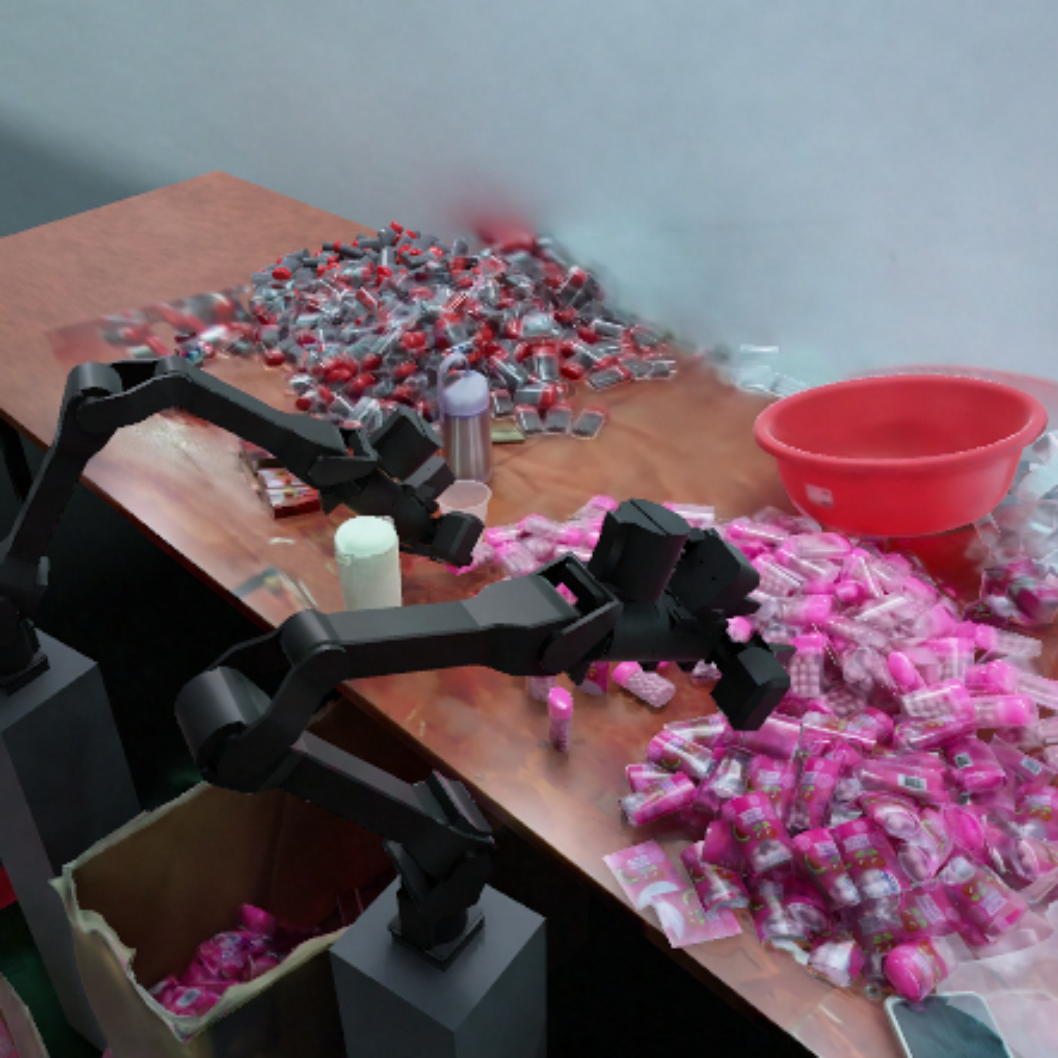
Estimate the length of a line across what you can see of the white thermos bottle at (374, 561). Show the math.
Actual span ≈ 6.6 cm
Edge pixels: (337, 565), (398, 560)
Span in pixels = √((398 - 337)² + (565 - 560)²) = 61 px
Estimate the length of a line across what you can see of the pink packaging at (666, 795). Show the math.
Actual span ≈ 7.0 cm
Edge pixels: (625, 814), (692, 784)
Span in pixels = √((692 - 625)² + (814 - 784)²) = 73 px
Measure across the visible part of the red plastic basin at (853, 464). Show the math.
Actual span ≈ 27.3 cm
Edge pixels: (773, 456), (1019, 456)
Span in pixels = 1019 - 773 = 246 px
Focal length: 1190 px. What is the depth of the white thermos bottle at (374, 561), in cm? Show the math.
Depth = focal length × actual span / span in pixels = 1190 × 6.6 / 61 = 128.8 cm
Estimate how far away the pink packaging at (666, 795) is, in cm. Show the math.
Depth = focal length × actual span / span in pixels = 1190 × 7.0 / 73 = 114.1 cm
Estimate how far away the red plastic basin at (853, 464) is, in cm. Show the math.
Depth = focal length × actual span / span in pixels = 1190 × 27.3 / 246 = 132.1 cm
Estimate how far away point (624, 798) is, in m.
1.16
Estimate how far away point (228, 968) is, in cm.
141.7
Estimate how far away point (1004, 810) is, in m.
1.10
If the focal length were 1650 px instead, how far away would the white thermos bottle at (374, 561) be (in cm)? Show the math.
Depth = focal length × actual span / span in pixels = 1650 × 6.6 / 61 = 178.5 cm
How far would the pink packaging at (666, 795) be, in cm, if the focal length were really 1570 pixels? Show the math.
Depth = focal length × actual span / span in pixels = 1570 × 7.0 / 73 = 150.5 cm
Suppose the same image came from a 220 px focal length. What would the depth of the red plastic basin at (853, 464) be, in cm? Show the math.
Depth = focal length × actual span / span in pixels = 220 × 27.3 / 246 = 24.4 cm
